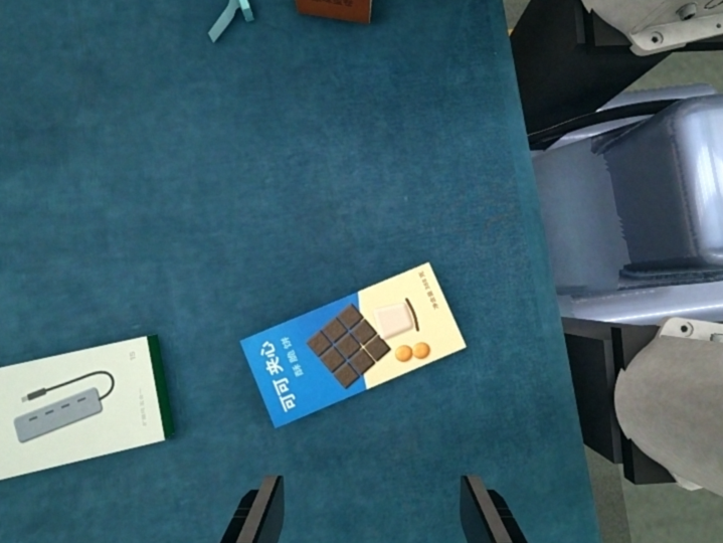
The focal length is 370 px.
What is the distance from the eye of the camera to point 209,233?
43.0 centimetres

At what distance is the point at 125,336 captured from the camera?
422 millimetres

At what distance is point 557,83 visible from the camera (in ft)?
1.773

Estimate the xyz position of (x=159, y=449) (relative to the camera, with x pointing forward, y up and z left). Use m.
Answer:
(0.415, -0.198, 0.225)

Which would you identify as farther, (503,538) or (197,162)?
(197,162)

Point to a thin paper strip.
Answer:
(224, 15)

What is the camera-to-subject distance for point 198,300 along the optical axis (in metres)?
0.426

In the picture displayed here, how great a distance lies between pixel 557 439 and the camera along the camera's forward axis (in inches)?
16.56

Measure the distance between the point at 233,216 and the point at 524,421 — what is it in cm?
40.8

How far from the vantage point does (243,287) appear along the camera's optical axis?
427mm

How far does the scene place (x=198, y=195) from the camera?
0.433m

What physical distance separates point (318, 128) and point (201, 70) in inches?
6.09

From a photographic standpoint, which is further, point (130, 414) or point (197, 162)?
point (197, 162)

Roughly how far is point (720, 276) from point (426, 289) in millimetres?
434

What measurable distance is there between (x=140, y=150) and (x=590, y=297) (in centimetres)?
84.3

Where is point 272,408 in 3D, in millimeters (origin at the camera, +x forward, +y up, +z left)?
(370, -136, 89)

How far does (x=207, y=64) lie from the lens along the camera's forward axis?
442 millimetres
